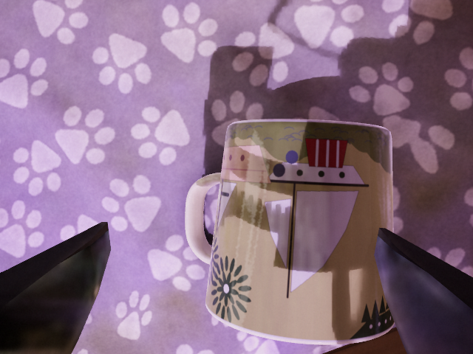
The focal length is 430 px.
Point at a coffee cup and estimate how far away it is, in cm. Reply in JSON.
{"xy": [293, 257], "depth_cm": 16.8}
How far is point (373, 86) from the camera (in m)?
0.239
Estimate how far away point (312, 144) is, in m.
0.169
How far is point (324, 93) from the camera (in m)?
0.241
